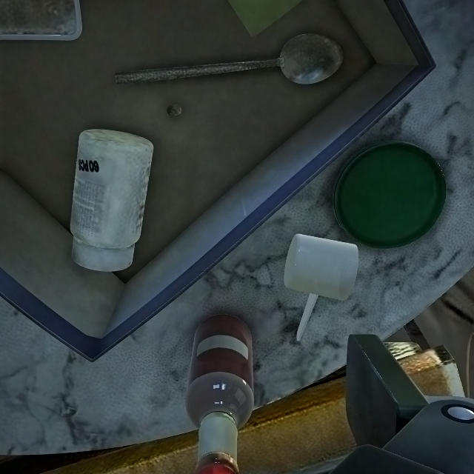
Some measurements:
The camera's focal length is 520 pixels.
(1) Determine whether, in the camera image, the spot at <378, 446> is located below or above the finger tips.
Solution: below
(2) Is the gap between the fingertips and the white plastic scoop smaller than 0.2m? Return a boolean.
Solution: false
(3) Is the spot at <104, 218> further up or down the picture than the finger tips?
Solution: up
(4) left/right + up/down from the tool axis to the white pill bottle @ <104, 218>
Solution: 0.08m to the left, then 0.00m up
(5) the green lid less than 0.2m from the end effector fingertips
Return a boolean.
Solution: false
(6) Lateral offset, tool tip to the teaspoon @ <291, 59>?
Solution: 0.05m to the right
